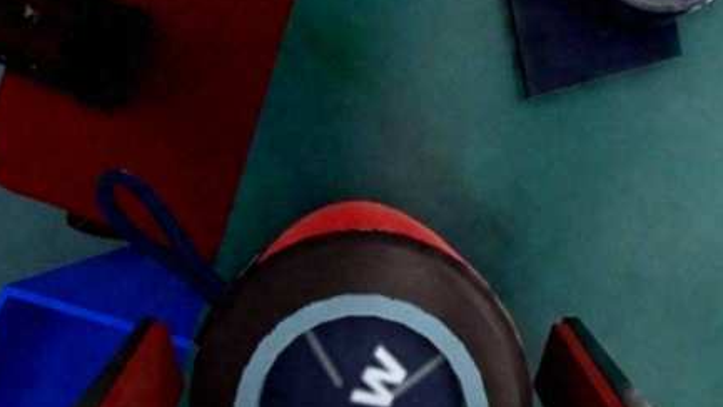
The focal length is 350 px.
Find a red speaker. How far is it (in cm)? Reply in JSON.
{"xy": [373, 377], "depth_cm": 7.1}
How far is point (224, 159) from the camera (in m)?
0.58
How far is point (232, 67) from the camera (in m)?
0.58
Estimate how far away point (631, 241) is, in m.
0.16
